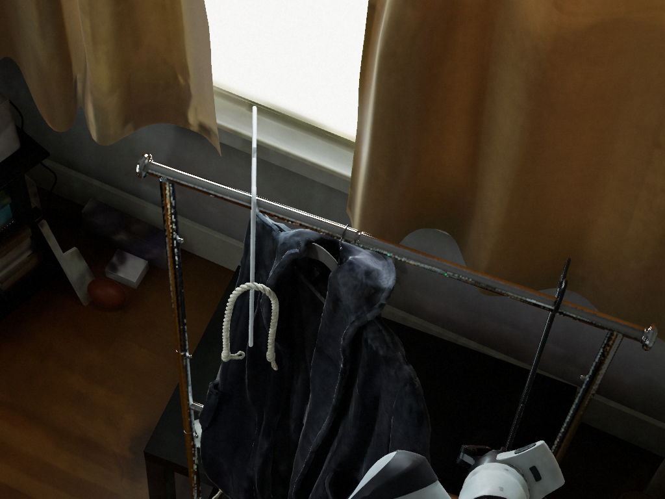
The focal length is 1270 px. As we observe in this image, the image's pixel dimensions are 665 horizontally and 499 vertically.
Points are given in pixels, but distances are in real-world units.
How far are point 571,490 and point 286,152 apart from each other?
123.7 centimetres

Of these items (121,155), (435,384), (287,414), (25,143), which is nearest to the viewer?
(287,414)

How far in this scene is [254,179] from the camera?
2.016 metres

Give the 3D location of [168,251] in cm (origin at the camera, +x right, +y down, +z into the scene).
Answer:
(-26.8, 0.3, 207.5)

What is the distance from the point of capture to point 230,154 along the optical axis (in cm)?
331.4

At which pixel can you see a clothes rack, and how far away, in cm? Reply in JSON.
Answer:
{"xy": [188, 179], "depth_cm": 190.2}

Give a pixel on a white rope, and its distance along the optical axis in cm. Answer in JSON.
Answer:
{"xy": [247, 286], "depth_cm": 201.9}

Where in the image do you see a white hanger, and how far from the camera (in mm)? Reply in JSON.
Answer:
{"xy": [252, 258], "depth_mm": 2000}

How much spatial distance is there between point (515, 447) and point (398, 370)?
116.2 centimetres

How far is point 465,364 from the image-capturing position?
122.54 inches

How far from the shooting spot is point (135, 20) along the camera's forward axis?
2.796m

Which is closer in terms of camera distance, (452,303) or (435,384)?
(435,384)

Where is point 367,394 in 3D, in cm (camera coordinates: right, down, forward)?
(5.7, 23.3, 203.2)

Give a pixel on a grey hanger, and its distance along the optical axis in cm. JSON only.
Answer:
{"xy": [320, 251], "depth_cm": 196.4}

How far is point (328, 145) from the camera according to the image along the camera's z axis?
119.27 inches

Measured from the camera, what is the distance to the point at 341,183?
316.0 cm

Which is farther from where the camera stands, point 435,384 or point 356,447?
point 435,384

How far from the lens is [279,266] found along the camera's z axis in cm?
199.9

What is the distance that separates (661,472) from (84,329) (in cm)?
163.7

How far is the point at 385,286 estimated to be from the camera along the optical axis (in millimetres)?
1940

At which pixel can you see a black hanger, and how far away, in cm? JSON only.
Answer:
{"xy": [565, 282], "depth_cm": 178.3}

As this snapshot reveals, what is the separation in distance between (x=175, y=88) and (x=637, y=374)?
1386 millimetres
